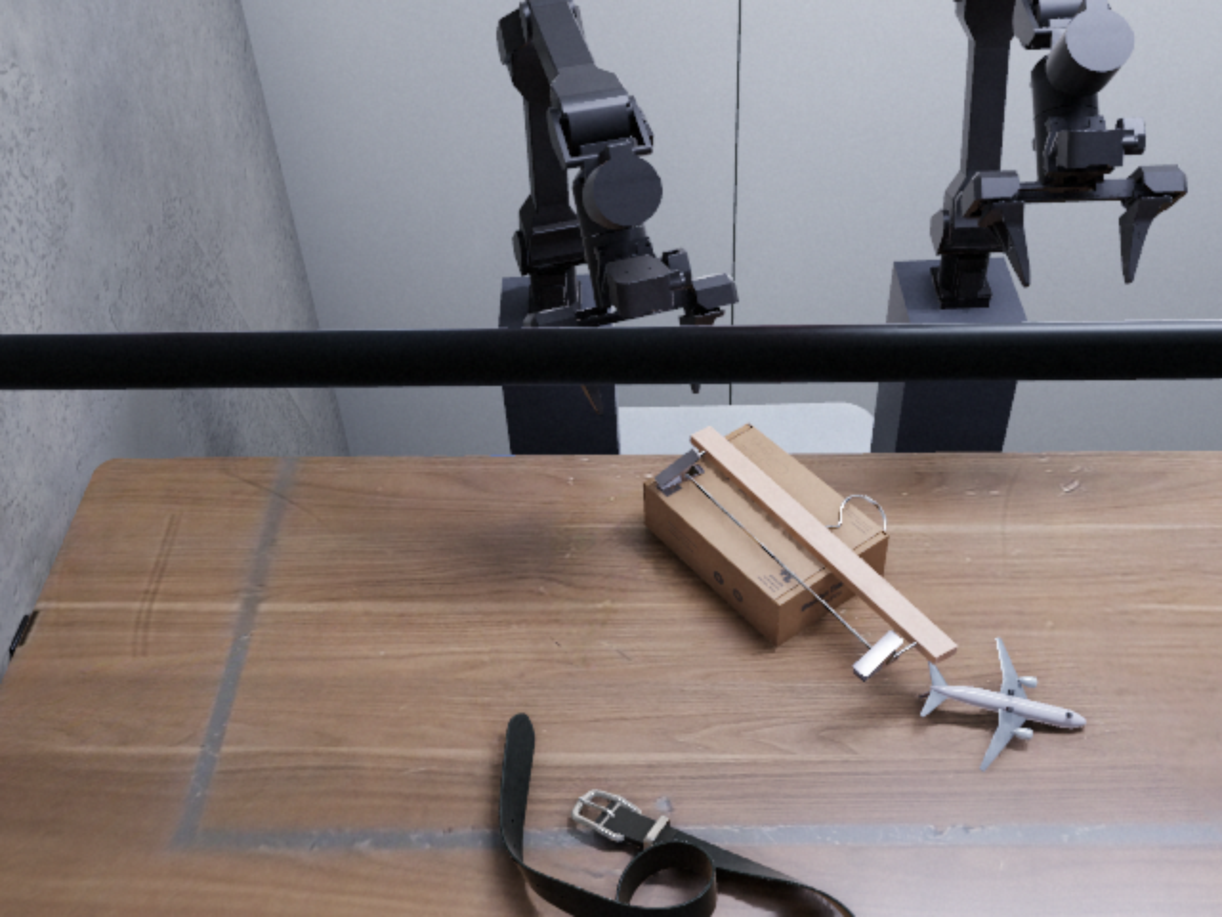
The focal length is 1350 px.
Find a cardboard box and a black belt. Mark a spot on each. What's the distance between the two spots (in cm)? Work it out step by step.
Cardboard box: pixel (778, 606), depth ≈ 124.8 cm
Black belt: pixel (653, 837), depth ≈ 112.6 cm
Difference in the image plane ≈ 21.5 cm
Depth difference = 124.8 - 112.6 = 12.2 cm
Total distance = sqrt(difference in the image plane^2 + depth difference^2) = sqrt(21.5^2 + 12.2^2) = 24.7 cm
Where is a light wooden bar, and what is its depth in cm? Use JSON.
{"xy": [747, 474], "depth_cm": 134.9}
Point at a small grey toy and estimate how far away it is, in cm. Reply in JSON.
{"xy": [1020, 707], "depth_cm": 120.0}
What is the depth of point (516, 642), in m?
1.307
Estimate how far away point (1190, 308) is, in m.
2.383
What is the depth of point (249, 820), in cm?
117.9
